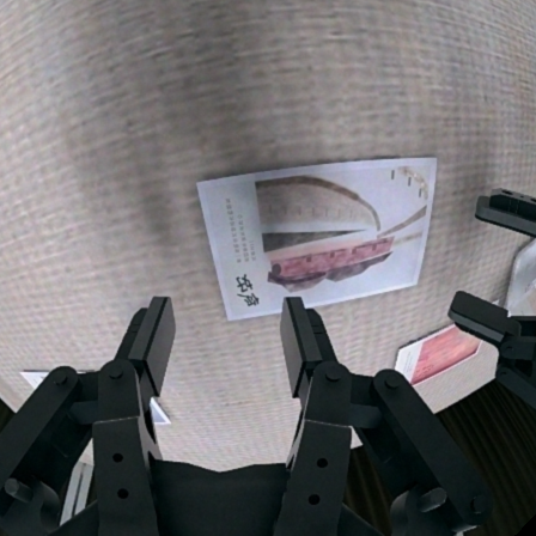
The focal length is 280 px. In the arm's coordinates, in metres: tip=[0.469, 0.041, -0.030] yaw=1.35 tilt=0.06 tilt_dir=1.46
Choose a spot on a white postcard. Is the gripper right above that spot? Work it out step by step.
White postcard: pixel (326, 221)
Where the gripper would land: (224, 266)
Offset right in the picture ≈ 0.056 m
Offset up in the picture ≈ 0.026 m
Picture right, in the arm's axes = (cos(yaw), sin(yaw)) = (cos(1.35), sin(1.35)) = (0.219, 0.976)
Picture up, in the arm's axes = (-sin(yaw), cos(yaw)) = (-0.976, 0.219)
Move = offset right * picture right + offset up * picture up = 0.056 * (0.219, 0.976) + 0.026 * (-0.976, 0.219) = (-0.013, 0.060) m
Target = tip + move = (0.469, 0.041) + (-0.013, 0.060) = (0.456, 0.101) m
Distance to move = sqrt((-0.013)^2 + 0.060^2) = 0.061 m
Lined up (within 0.02 m)? 0.061 >= 0.02, so no
